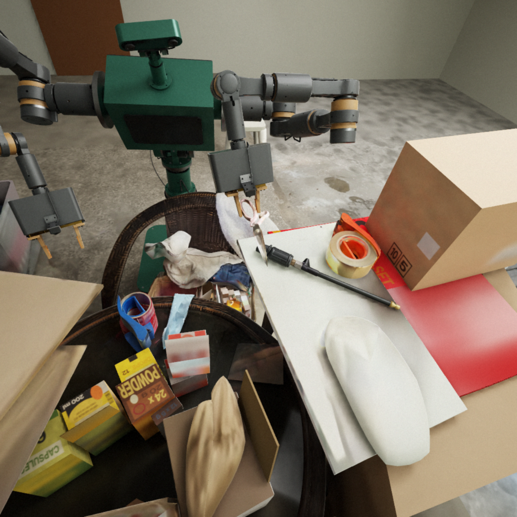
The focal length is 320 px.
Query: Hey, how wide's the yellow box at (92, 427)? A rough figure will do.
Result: 0.13 meters.
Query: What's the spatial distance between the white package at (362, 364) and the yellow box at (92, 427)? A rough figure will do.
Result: 0.55 meters.
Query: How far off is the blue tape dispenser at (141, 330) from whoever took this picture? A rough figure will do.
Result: 0.82 meters.
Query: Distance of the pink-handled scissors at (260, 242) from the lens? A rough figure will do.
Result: 0.72 meters.
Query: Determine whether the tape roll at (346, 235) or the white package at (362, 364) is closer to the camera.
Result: The white package.
